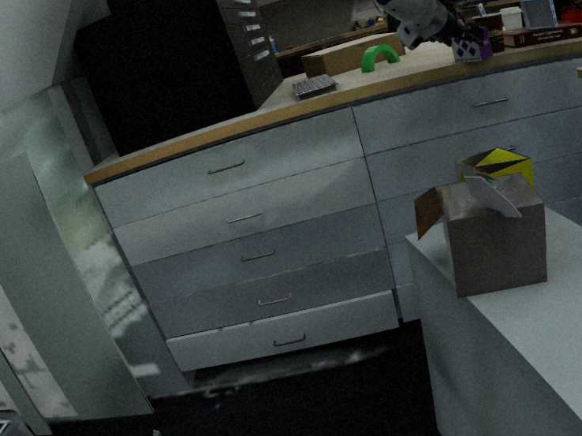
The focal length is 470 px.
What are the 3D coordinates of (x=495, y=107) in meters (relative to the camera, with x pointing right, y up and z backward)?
(0.565, 0.311, -1.208)

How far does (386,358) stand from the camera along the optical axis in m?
1.519

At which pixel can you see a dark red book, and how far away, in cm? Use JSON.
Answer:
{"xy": [544, 37], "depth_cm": 116.7}

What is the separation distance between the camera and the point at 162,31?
1.248m

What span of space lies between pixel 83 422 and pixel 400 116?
159.7cm

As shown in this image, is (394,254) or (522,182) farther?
(394,254)

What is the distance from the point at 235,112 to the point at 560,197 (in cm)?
101.4

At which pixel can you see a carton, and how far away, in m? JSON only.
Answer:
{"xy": [509, 238], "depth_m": 0.658}

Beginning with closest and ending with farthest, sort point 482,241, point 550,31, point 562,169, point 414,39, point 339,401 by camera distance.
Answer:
point 482,241
point 414,39
point 550,31
point 562,169
point 339,401

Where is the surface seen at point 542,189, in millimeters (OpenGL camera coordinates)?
(756, 95, -1292)

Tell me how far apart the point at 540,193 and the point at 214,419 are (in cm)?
127.4

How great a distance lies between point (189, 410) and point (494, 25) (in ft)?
5.152

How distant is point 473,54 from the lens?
1129 mm

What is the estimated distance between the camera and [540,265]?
66.6 centimetres

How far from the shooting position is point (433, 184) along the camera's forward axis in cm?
130.8

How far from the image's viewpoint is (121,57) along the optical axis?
127.7cm

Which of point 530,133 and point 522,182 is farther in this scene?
point 530,133

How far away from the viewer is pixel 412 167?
4.236 ft

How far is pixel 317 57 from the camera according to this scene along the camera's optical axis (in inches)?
62.02
